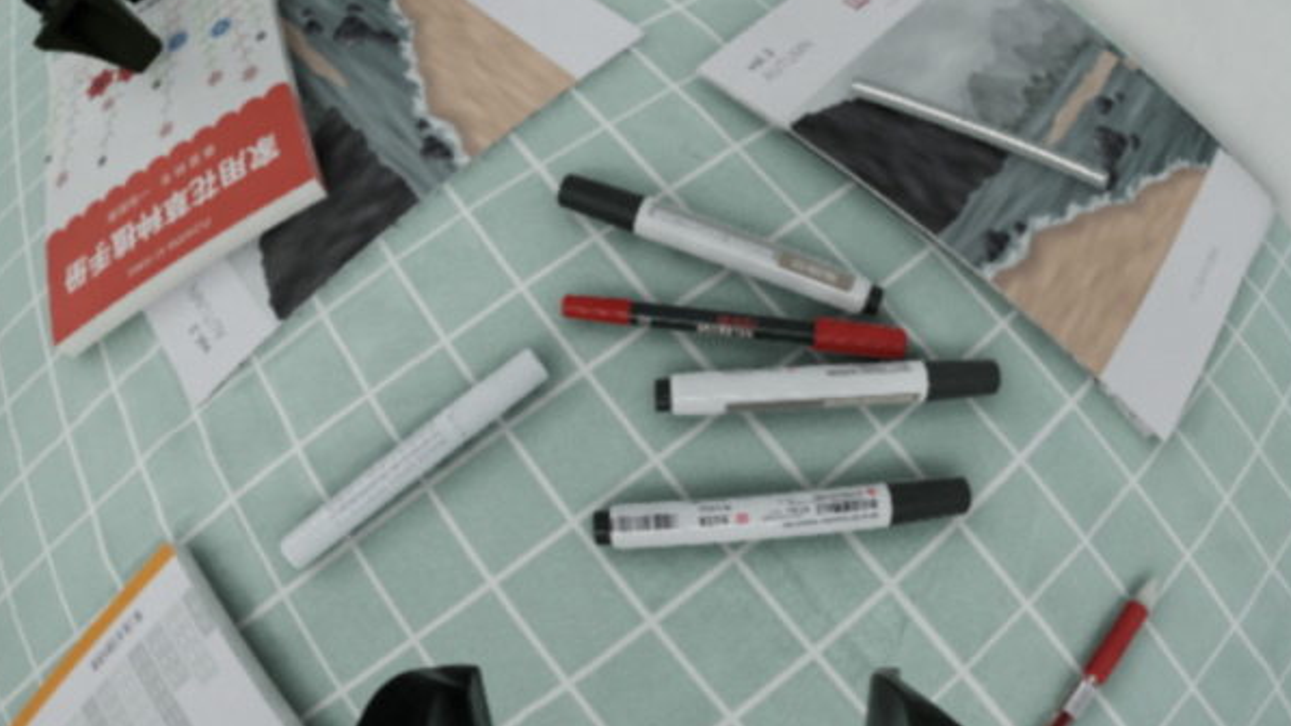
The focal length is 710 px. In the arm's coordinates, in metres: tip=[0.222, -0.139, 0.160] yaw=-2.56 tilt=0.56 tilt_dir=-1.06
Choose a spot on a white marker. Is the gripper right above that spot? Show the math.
White marker: at (427, 450)
Going straight down, the gripper lands at: (669, 655)
Gap right in the picture ≈ -0.091 m
Gap up in the picture ≈ 0.073 m
Picture right, in the arm's axes = (cos(yaw), sin(yaw)) = (cos(-2.56), sin(-2.56)) = (-0.836, -0.549)
Picture up, in the arm's axes = (-sin(yaw), cos(yaw)) = (0.549, -0.836)
Move = gap right × picture right + gap up × picture up = -0.091 × (-0.836, -0.549) + 0.073 × (0.549, -0.836) = (0.116, -0.011) m
New position = tip + move = (0.222, -0.139) + (0.116, -0.011) = (0.338, -0.150) m
Length of the move = √(0.116² + (-0.011)²) = 0.117 m
Lined up (within 0.02 m)? 0.117 ≥ 0.02, so no
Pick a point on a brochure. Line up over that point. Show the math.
Brochure: at (414, 18)
Going straight down, the gripper lands at: (669, 655)
Gap right in the picture ≈ -0.146 m
Gap up in the picture ≈ 0.314 m
Picture right, in the arm's axes = (cos(yaw), sin(yaw)) = (cos(-2.56), sin(-2.56)) = (-0.836, -0.549)
Picture up, in the arm's axes = (-sin(yaw), cos(yaw)) = (0.549, -0.836)
Move = gap right × picture right + gap up × picture up = -0.146 × (-0.836, -0.549) + 0.314 × (0.549, -0.836) = (0.294, -0.182) m
New position = tip + move = (0.222, -0.139) + (0.294, -0.182) = (0.516, -0.321) m
Length of the move = √(0.294² + (-0.182)²) = 0.346 m
Lined up before moving (within 0.02 m)? 0.346 ≥ 0.02, so no
